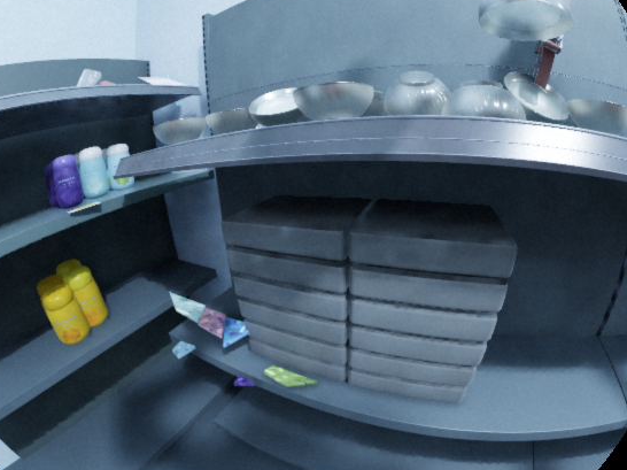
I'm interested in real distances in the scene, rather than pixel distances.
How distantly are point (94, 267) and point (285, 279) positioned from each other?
0.877 metres

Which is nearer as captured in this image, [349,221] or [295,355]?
[349,221]

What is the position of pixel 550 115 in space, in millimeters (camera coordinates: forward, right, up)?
(269, 368, 174)

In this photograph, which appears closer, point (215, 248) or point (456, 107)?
point (456, 107)

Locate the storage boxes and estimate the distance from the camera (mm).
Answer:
(368, 382), 460 mm

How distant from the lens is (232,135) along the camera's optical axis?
32.9 cm

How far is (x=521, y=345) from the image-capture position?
48.5 cm

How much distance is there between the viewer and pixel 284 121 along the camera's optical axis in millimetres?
413

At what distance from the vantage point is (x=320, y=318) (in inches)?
17.94

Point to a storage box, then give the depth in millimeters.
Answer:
(281,221), 428 millimeters

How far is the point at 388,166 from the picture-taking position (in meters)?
0.554

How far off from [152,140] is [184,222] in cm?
40.0

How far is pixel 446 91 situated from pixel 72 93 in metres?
0.760

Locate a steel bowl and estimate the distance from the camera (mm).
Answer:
(513, 10), 175 mm

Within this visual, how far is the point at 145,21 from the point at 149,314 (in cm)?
129.6

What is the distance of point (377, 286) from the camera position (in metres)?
0.376

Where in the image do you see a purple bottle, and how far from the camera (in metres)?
(66, 197), 0.467 metres

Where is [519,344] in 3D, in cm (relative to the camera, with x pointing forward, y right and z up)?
(49.1, 51.0, -27.3)

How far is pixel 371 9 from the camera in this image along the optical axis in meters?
0.442

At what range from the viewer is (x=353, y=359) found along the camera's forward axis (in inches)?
17.77

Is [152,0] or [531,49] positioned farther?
[152,0]
